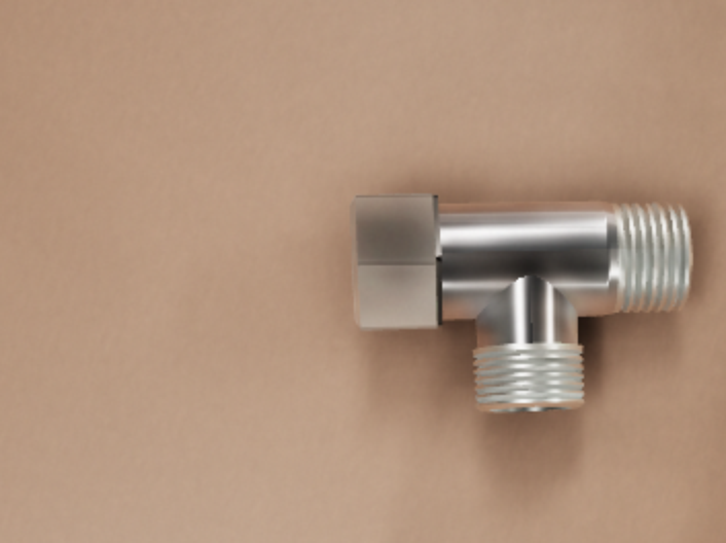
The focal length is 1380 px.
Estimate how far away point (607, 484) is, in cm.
25.2
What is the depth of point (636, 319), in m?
0.26
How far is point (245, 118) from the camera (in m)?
0.26
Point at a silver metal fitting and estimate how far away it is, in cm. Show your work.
Pixel: (424, 258)
Edge pixels: (354, 299), (679, 310)
Span in pixels = sqrt((679 - 354)**2 + (310 - 299)**2) = 325 px
Real span ~ 5.7 cm
Distance from the camera = focal length * real span / span in pixels = 1380 * 5.7 / 325 = 24.2 cm
